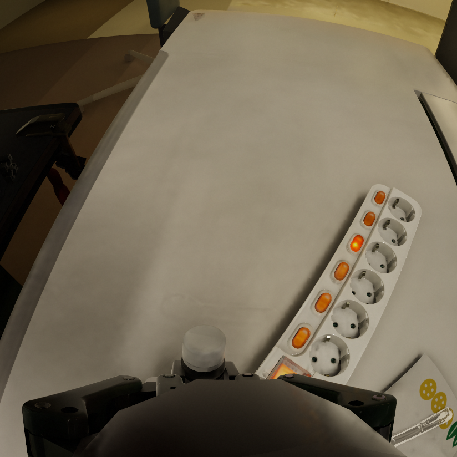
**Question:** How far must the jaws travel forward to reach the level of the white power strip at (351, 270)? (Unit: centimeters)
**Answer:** roughly 11.5 centimeters

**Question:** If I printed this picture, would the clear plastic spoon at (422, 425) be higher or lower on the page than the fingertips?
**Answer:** lower

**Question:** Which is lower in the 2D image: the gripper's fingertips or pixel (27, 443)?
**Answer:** pixel (27, 443)

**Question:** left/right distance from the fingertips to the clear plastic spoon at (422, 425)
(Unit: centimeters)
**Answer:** 22.0 centimeters to the right

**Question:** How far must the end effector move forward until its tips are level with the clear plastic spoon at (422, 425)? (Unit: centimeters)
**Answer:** roughly 6.0 centimeters

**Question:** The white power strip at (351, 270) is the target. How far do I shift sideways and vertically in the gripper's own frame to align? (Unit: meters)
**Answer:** 0.156 meters to the right, then 0.068 meters up

